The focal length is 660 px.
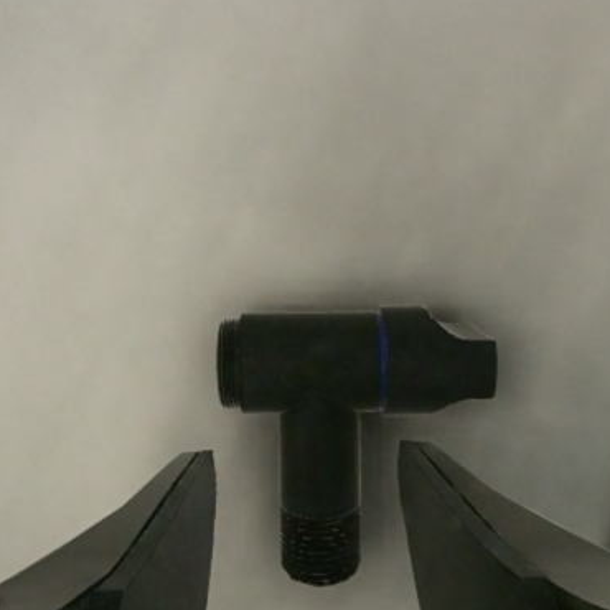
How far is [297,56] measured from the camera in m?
0.164

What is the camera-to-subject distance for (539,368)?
175mm

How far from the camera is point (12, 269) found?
0.166 meters

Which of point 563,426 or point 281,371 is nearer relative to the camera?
point 281,371

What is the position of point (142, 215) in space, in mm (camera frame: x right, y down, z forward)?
(-41, -23, 166)

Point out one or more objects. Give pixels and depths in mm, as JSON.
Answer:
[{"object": "black t-shaped fitting", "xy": [333, 389], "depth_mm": 148}]

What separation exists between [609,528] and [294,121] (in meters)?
0.139

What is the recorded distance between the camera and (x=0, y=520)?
0.566 feet

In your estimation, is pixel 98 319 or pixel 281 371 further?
pixel 98 319

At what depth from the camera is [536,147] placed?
0.554 feet

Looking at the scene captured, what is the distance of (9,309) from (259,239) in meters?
0.066

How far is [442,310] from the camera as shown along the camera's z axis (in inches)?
6.77

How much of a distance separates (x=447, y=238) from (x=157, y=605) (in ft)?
0.375

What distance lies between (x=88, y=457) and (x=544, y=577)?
0.421 ft

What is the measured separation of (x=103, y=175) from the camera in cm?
16.5

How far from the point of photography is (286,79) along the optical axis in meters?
0.164

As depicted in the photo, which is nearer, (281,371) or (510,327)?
(281,371)

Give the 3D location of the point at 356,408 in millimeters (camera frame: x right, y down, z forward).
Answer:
(12, 24, 152)
